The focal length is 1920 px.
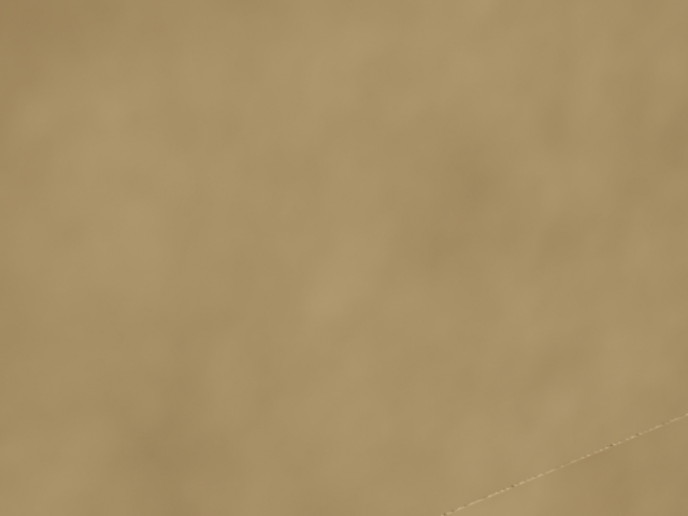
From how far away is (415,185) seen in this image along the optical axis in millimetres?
785

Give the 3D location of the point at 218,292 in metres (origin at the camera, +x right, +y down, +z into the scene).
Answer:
(-0.049, 0.014, 0.751)

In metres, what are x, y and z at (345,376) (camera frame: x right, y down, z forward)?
(0.001, 0.049, 0.797)

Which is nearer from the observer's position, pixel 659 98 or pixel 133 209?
pixel 133 209

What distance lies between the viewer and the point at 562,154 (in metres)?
0.821

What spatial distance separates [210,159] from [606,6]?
192 mm

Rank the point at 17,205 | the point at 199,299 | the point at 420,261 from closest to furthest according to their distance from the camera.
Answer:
the point at 17,205 → the point at 199,299 → the point at 420,261

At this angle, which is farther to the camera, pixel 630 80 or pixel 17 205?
pixel 630 80

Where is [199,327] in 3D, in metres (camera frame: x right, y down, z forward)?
(-0.056, 0.027, 0.751)

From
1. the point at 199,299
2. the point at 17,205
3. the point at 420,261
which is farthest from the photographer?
the point at 420,261

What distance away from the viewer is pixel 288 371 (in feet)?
2.562

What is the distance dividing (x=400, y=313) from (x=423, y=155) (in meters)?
0.068

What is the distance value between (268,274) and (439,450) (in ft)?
0.428

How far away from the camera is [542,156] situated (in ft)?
2.676

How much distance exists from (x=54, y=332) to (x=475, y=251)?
0.192 m

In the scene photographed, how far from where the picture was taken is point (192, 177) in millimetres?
728

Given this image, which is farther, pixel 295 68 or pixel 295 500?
pixel 295 500

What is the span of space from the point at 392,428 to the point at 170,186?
0.534 feet

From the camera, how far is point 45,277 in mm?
709

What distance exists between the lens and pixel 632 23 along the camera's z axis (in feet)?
2.686

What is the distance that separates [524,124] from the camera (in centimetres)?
80.5

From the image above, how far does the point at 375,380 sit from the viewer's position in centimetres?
80.6
